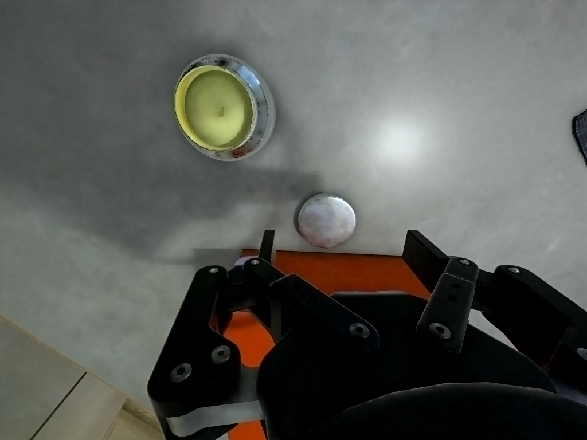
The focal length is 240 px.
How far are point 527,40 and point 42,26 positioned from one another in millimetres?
420

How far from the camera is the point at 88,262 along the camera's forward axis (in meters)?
0.295

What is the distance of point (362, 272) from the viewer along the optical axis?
0.255 metres

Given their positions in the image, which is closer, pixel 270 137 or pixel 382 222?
pixel 270 137

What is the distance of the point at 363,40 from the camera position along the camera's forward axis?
0.207m

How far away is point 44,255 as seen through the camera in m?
0.292

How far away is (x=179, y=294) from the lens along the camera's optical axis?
1.033ft

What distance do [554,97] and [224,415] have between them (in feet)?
1.161

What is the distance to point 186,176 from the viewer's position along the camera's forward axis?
253 millimetres

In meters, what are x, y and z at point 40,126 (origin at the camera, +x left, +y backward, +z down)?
(0.250, -0.234, -0.093)

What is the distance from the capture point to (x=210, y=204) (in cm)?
26.6

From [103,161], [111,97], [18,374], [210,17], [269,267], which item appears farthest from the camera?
[18,374]

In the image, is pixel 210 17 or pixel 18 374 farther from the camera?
pixel 18 374

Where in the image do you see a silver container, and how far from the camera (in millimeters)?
[222,118], 190 millimeters

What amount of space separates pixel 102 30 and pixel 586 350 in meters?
0.348

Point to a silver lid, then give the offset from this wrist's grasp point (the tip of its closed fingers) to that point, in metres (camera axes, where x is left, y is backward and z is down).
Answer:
[323,227], offset (0.000, -0.091, -0.003)

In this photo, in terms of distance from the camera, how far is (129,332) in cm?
34.2

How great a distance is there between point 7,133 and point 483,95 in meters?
0.467

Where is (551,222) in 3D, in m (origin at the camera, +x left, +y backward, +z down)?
(-0.300, -0.275, 0.003)
